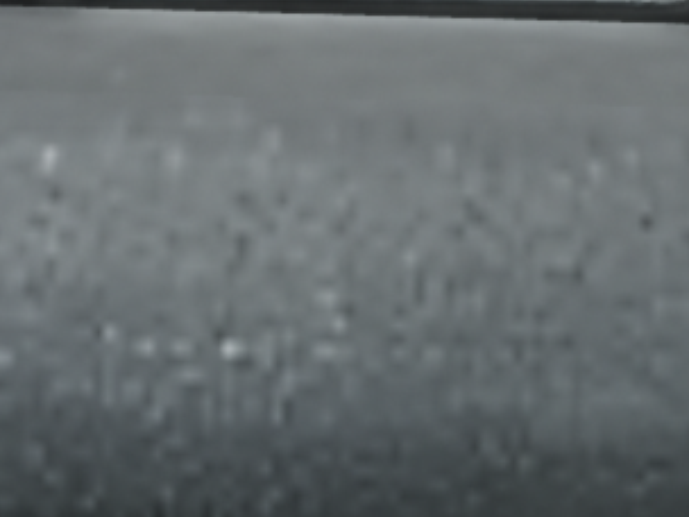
- What depth does the camera see the large grey cylinder @ x=336, y=375 at? Answer in centimetres.
- 6.8 centimeters
- Estimate the real-world distance between the large grey cylinder @ x=336, y=375 and the spot at pixel x=538, y=69. Answer in centimetres.
- 1.8 centimeters
- Checking: how far is the spot at pixel x=211, y=311 from my camera right now? Answer in centimetres.
- 6.8 centimeters
- From the camera, how far is the spot at pixel x=152, y=232? Answer in centimetres.
- 6.8 centimeters
- Does the spot at pixel x=538, y=69 lie beyond 20 centimeters of the camera? Answer yes or no.
- no
